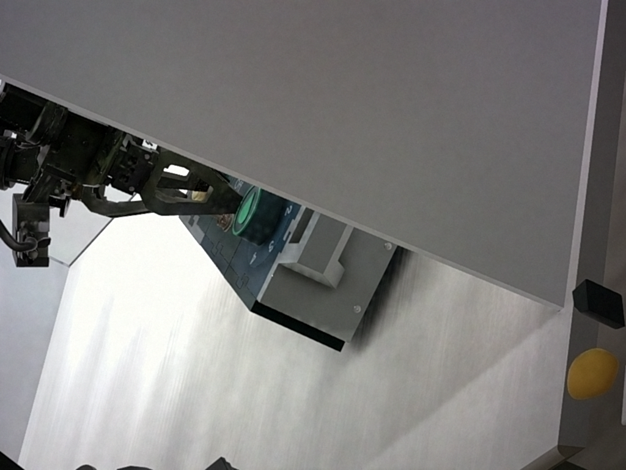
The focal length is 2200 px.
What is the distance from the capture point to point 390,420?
4.894 ft

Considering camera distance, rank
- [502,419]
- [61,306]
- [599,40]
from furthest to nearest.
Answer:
[61,306]
[599,40]
[502,419]

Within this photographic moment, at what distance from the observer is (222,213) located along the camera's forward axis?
64.73 inches

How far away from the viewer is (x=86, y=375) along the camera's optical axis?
7.493 ft

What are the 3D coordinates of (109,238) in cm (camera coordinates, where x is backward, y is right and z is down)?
(-243.6, -22.6, 0.4)

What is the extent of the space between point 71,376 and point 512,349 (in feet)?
3.457

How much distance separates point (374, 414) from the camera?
1522mm

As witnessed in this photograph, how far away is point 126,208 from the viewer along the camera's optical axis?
1.823 metres

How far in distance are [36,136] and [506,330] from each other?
0.429 metres

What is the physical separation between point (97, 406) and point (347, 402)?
26.18 inches

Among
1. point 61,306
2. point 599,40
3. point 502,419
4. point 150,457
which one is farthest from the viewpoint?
point 61,306

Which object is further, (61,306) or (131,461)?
(61,306)

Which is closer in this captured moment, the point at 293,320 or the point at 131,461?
the point at 293,320

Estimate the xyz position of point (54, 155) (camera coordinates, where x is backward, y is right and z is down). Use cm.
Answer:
(-163.6, -19.2, -5.9)

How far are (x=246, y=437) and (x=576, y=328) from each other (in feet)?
1.652

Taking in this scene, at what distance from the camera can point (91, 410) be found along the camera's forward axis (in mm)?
2209

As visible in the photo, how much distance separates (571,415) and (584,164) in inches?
7.18

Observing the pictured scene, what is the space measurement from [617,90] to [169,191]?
52.9 cm

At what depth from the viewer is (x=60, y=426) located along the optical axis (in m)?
2.294

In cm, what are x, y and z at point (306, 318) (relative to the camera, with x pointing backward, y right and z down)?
(-157.1, -0.5, 6.0)

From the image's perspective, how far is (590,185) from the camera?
136.0 cm

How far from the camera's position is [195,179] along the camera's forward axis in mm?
1713

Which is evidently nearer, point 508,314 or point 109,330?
point 508,314
